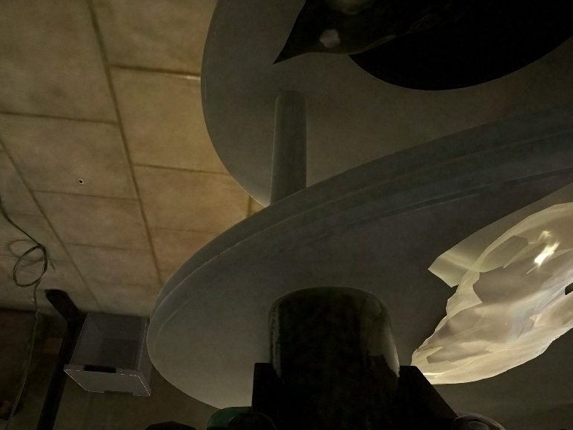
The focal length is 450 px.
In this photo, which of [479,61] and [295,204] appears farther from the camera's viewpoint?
[479,61]

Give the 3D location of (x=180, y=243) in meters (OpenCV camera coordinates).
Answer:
(-0.340, 0.093, 1.438)

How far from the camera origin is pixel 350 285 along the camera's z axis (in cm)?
18.7

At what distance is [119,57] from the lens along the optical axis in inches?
32.85

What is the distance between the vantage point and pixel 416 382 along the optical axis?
143mm

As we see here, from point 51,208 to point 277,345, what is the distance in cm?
133.0

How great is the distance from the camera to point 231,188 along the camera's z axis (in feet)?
3.865

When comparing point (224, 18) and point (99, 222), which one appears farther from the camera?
point (99, 222)

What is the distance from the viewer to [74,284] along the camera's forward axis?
1.750m

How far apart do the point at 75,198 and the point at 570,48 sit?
1186 mm

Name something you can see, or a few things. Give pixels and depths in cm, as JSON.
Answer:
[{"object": "grey box", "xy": [107, 355], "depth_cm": 190.6}, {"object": "crumpled plastic packet", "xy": [532, 293], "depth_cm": 14.1}]

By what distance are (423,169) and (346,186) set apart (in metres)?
0.025

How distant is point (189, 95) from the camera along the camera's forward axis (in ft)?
2.994

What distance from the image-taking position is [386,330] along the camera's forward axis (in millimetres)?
147

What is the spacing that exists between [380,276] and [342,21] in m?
0.167

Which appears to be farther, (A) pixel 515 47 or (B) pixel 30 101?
(B) pixel 30 101

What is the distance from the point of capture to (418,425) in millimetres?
134

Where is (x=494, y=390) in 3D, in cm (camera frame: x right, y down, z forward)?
(14.3, 12.1, 32.3)
